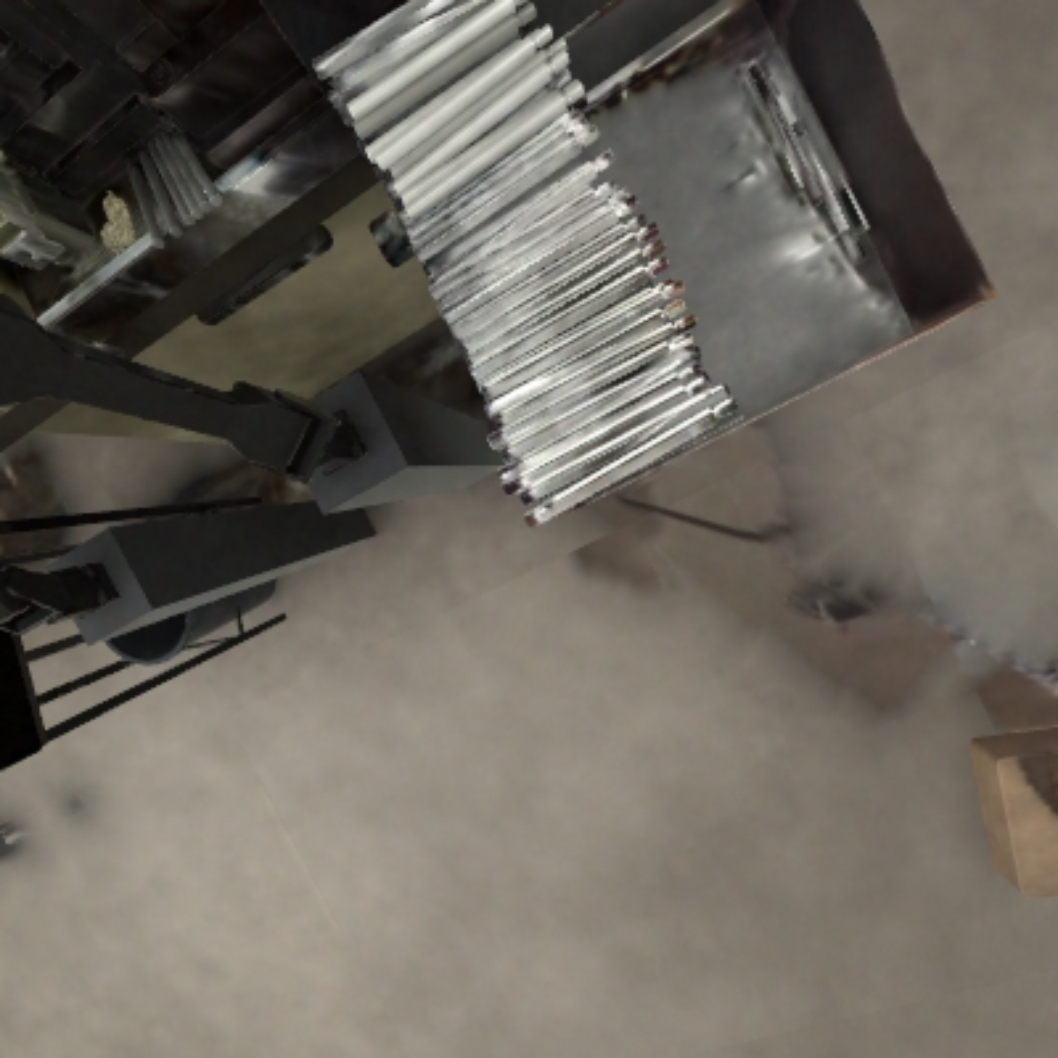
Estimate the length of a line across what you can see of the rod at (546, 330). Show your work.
Physical span ~ 17.0 cm
Edges: (470, 375), (666, 261)
Apparent span = sqrt((666 - 470)**2 + (375 - 261)**2) = 227 px
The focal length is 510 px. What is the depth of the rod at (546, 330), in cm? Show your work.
Depth = focal length * physical span / apparent span = 510 * 17.0 / 227 = 38.2 cm
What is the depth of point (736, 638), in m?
1.44
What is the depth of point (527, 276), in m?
0.41
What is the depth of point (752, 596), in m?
1.42
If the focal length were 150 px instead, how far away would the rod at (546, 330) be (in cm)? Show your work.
Depth = focal length * physical span / apparent span = 150 * 17.0 / 227 = 11.2 cm
